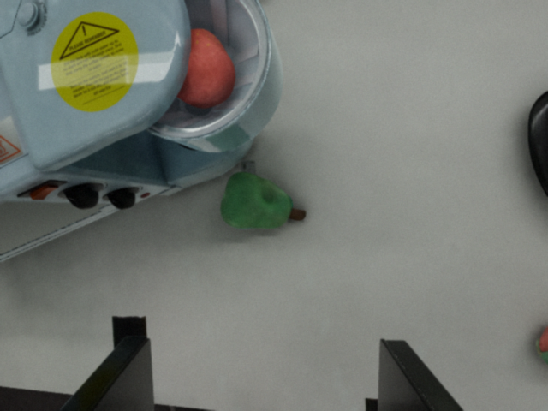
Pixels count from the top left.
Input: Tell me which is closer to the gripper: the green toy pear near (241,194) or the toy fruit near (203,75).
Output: The toy fruit.
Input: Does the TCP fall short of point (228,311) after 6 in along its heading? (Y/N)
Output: Y.
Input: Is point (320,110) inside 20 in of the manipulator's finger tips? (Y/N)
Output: Y.
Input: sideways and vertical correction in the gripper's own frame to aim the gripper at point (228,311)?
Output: 2.2 in to the left and 4.5 in down.
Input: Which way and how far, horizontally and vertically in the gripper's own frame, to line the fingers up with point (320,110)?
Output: 2.3 in to the right and 5.2 in up.
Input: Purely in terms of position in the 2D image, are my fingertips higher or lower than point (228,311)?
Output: Lower.
